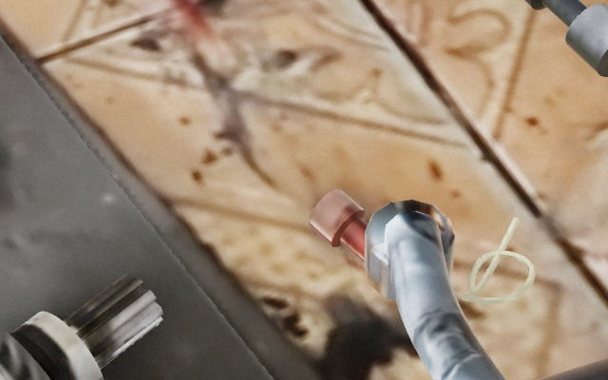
which one closer to camera, the pinkish red cylinder @ (x=335, y=217) or pixel (x=415, y=287)? Answer: pixel (x=415, y=287)
Estimate the camera's range to pixel (x=150, y=348). Answer: 0.580 m
Could you work out the distance between pixel (x=63, y=259) and pixel (x=41, y=264)? Answer: 0.006 m
checking depth order, pixel (x=41, y=264) or pixel (x=416, y=277) nearer the camera? Answer: pixel (x=416, y=277)
